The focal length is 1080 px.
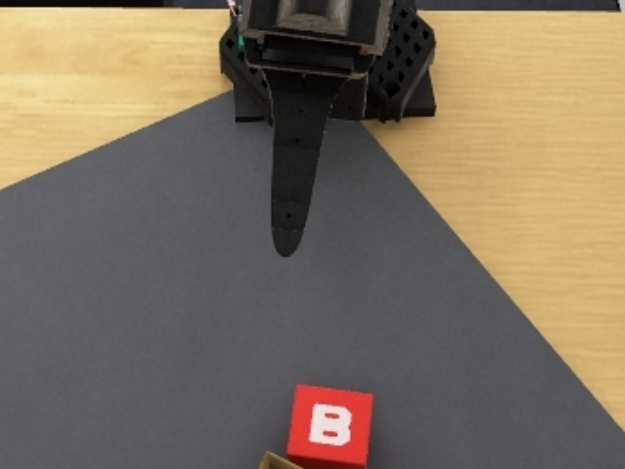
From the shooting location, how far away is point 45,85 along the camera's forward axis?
1.811 feet

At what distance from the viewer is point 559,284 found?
48.9 cm

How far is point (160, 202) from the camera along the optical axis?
507 mm

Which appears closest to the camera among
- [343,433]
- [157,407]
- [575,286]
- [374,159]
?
[343,433]

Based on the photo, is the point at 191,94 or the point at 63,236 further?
the point at 191,94

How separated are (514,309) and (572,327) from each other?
25mm

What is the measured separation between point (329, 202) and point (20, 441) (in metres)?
0.177

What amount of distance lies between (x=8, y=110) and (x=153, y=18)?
96 mm

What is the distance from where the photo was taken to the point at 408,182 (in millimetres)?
517

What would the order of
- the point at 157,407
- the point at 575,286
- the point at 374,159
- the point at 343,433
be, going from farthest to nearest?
the point at 374,159 → the point at 575,286 → the point at 157,407 → the point at 343,433

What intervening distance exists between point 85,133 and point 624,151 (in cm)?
26.4

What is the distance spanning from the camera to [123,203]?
1.659 ft

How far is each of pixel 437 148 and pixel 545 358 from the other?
0.402ft

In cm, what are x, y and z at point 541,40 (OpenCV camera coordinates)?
(12.0, -10.2, 57.8)

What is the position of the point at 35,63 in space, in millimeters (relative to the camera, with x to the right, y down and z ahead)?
(-146, -90, 561)

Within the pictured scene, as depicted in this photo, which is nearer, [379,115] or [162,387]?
[162,387]

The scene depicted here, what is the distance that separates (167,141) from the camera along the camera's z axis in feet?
1.734

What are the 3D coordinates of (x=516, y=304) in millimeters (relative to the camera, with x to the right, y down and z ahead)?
(89, 31, 482)

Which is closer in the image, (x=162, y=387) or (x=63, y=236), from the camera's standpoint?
(x=162, y=387)

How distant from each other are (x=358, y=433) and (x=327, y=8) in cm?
18.6

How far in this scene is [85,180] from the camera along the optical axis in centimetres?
51.3

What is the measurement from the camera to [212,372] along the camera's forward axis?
0.455 m

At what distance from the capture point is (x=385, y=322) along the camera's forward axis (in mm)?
472
